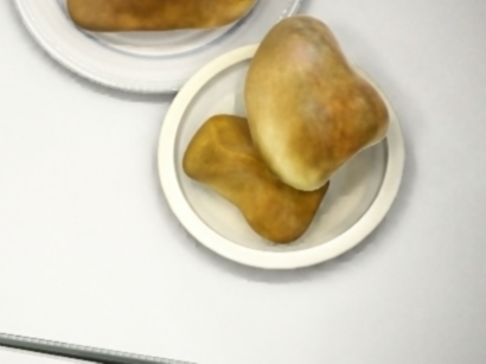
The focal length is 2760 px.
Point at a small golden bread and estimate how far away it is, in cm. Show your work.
Pixel: (314, 104)
Edge pixels: (252, 139), (353, 64)
Size in pixels = √((353 - 252)² + (139 - 64)²) = 126 px
Actual size ≈ 7.4 cm
Distance = focal length × actual size / size in pixels = 2760 × 7.4 / 126 = 162.1 cm
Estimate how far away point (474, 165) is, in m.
1.662
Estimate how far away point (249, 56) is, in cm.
167.9
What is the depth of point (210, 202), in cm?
166.3
